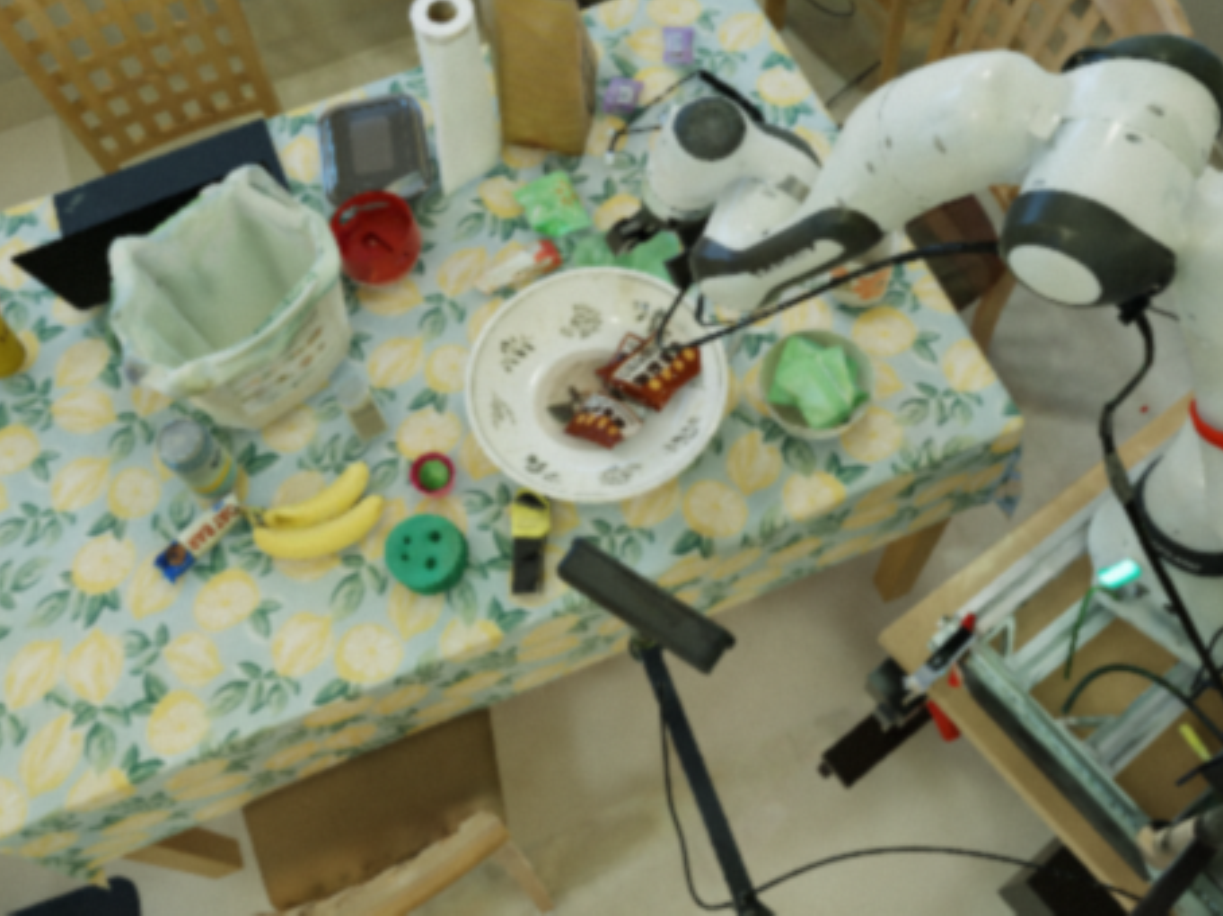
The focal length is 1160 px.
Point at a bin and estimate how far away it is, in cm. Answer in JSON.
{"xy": [222, 297], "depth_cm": 149.5}
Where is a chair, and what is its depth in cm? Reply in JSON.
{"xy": [424, 779], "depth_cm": 158.0}
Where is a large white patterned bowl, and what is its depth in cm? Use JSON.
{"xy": [553, 356], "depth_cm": 154.7}
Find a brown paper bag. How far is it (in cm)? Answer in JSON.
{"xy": [542, 106], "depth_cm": 161.4}
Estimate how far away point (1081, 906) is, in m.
1.612
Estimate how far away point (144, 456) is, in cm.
154.0
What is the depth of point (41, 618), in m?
1.449
